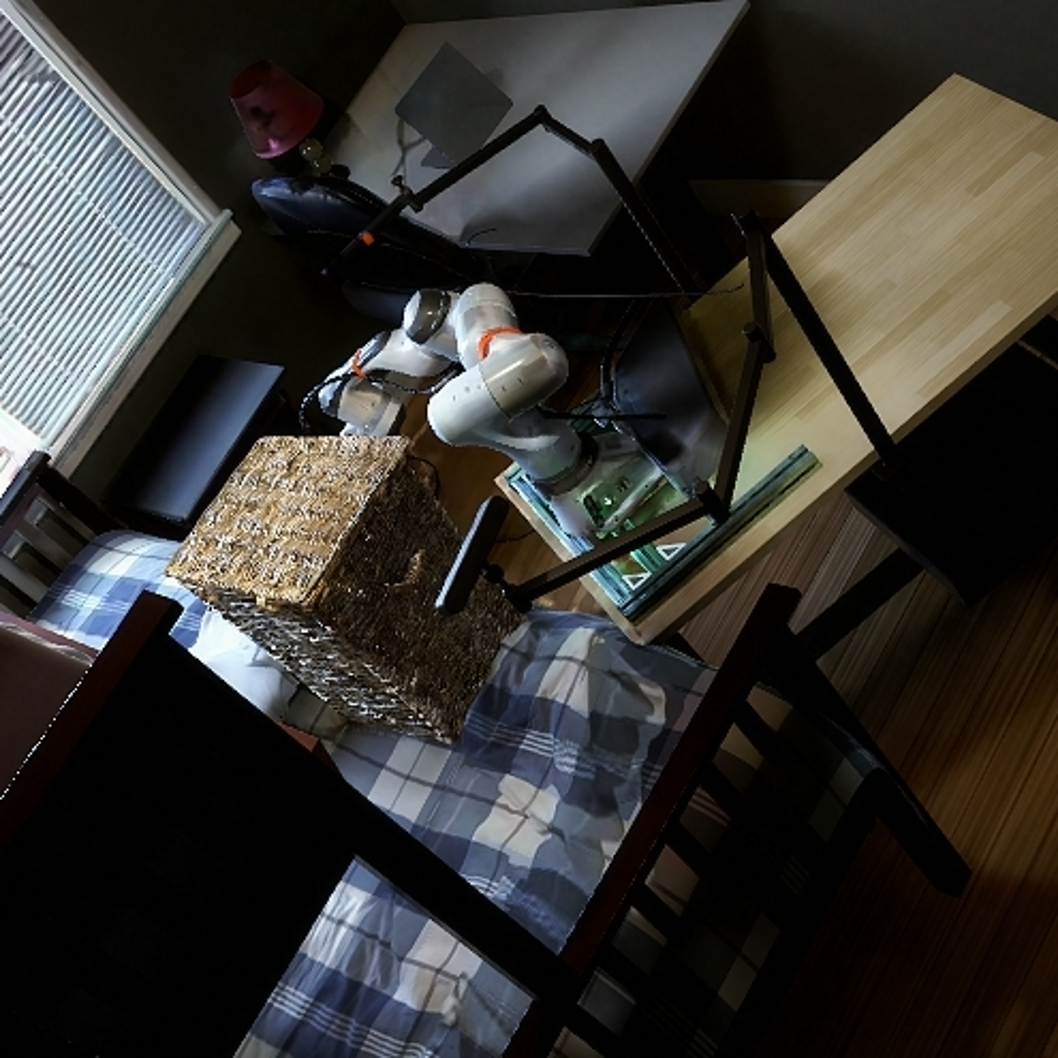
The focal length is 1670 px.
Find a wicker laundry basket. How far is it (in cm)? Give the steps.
Position in the image: (345, 614)
Edges: (237, 466), (491, 668)
Size in pixels = sqrt((491 - 237)^2 + (668 - 466)^2) = 325 px
Actual size ≈ 58.4 cm
Distance from the camera = focal length * actual size / size in pixels = 1670 * 58.4 / 325 = 300.1 cm
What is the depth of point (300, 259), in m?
4.546
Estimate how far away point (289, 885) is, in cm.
198.3
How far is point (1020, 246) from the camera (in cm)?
284.4
